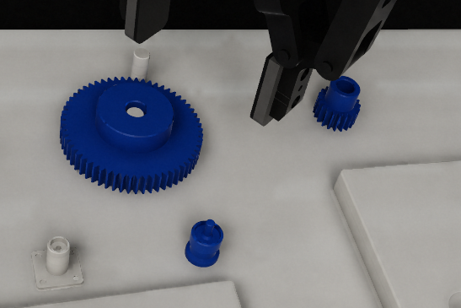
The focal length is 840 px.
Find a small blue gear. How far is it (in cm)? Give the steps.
Pixel: (340, 105)
Opposite edges: (328, 129), (348, 77)
Apparent span = sqrt((348 - 328)^2 + (129 - 77)^2) = 56 px
Physical span ≈ 2.7 cm
Depth = focal length * physical span / apparent span = 840 * 2.7 / 56 = 40.5 cm
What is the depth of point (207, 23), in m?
0.46
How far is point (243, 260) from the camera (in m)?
0.36
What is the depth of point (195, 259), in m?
0.35
